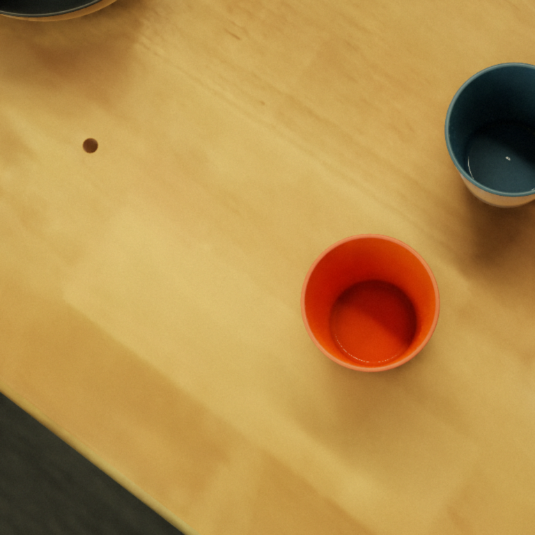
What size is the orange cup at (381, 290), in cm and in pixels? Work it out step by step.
Physical size ≈ 7.7 cm
Endpoints: (321, 351), (419, 253)
Size in the image = √((419 - 321)² + (351 - 253)²) = 139 px
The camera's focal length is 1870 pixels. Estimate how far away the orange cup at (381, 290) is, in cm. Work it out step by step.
Distance = focal length · physical size / size in the image = 1870 · 7.7 / 139 = 103.6 cm
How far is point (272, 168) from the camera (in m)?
1.140
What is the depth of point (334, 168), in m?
1.137
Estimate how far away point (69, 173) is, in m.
1.149
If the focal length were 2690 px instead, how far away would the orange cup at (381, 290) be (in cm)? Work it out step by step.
Distance = focal length · physical size / size in the image = 2690 · 7.7 / 139 = 149.0 cm
